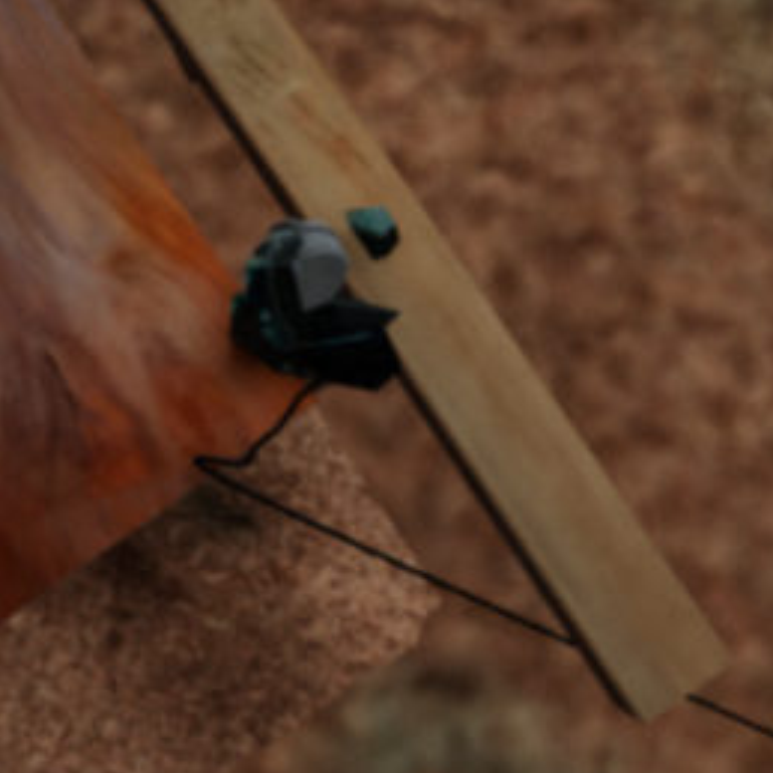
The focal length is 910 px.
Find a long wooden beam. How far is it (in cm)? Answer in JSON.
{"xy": [550, 517], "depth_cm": 141.5}
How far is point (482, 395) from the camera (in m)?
1.440
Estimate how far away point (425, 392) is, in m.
1.447
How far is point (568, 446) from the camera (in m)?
1.431
